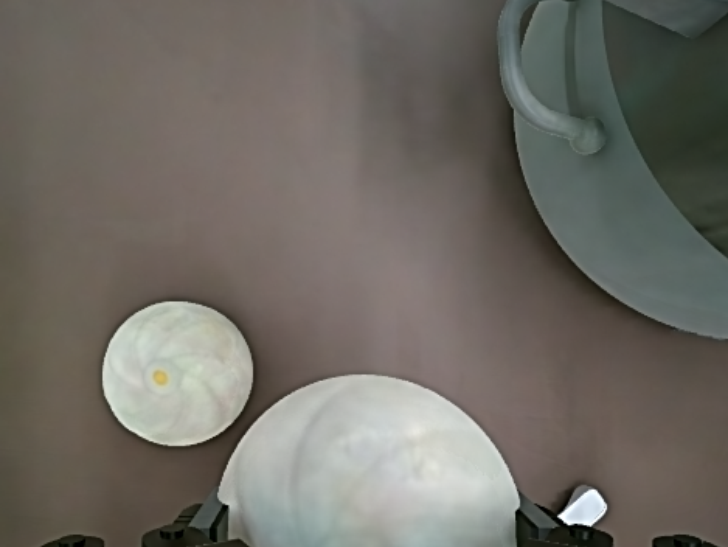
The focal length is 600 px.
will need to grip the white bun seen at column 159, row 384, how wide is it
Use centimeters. 7.9 centimeters
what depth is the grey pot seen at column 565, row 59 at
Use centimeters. 25.0 centimeters
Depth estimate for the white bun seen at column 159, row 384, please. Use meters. 0.304 meters
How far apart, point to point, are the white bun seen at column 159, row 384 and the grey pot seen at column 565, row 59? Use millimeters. 240 millimeters
